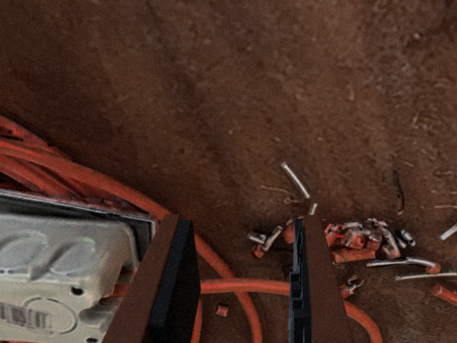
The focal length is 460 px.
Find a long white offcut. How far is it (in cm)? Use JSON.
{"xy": [450, 273], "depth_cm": 28.1}
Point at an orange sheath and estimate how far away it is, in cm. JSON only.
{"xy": [453, 299], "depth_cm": 28.9}
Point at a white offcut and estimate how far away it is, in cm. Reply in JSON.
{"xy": [296, 180], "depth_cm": 25.0}
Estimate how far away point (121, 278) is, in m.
0.263
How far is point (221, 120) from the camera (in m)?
0.237
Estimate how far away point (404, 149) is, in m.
0.235
